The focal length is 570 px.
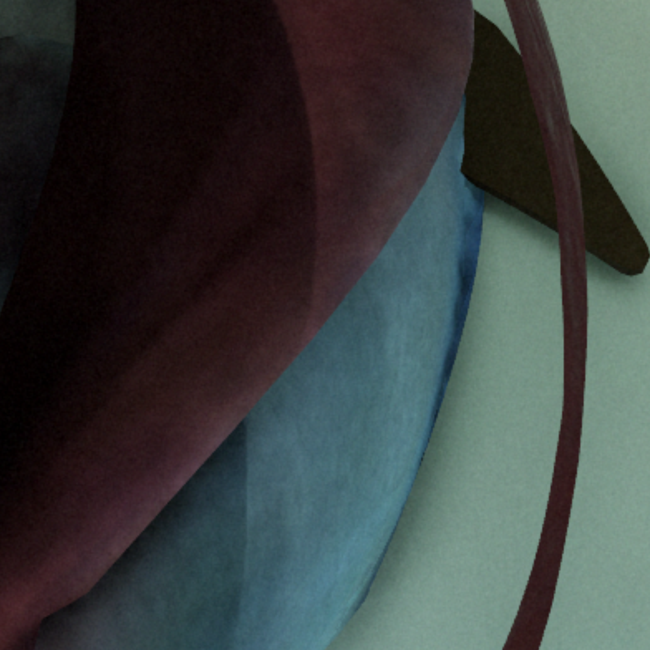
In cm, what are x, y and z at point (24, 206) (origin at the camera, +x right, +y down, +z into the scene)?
(-3.9, -1.7, 6.6)

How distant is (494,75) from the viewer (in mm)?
99

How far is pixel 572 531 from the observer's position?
0.074 metres

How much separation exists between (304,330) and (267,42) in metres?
0.027

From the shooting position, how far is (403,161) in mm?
46

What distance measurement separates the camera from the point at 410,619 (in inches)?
3.06

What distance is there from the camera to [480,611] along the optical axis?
0.075 m

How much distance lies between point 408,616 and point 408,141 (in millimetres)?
68

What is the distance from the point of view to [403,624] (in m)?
0.078

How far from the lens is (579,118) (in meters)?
0.094

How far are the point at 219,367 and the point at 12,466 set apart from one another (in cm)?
1.5

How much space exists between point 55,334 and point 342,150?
0.082 ft

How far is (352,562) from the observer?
2.67 inches

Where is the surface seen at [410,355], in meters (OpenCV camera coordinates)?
(0.012, 0.004, 0.077)

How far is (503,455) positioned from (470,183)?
0.153 feet

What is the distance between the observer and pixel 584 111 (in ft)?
0.309

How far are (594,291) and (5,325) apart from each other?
0.081 meters

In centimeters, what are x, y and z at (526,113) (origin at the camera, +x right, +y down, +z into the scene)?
(3.5, -3.9, 9.4)
